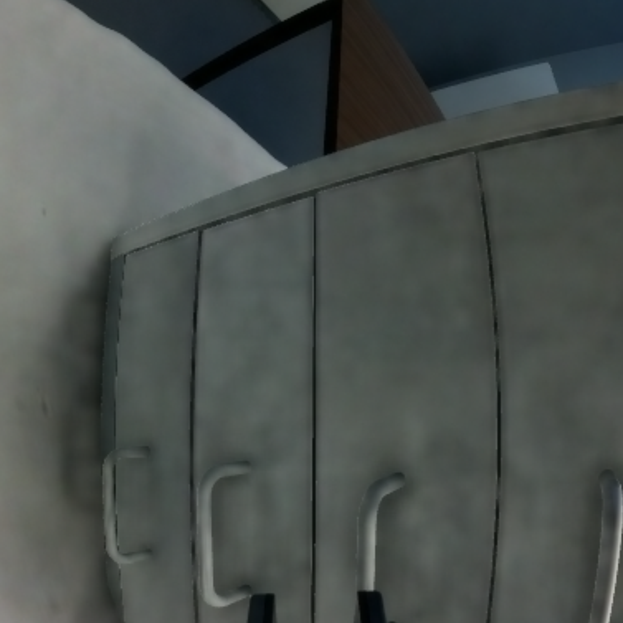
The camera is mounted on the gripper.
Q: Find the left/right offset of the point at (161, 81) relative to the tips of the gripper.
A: left 13.1 cm
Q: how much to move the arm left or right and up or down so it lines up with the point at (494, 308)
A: right 6.6 cm; up 7.9 cm
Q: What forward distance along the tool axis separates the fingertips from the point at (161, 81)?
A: 29.3 cm
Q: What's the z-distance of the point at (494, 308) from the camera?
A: 15.5 cm
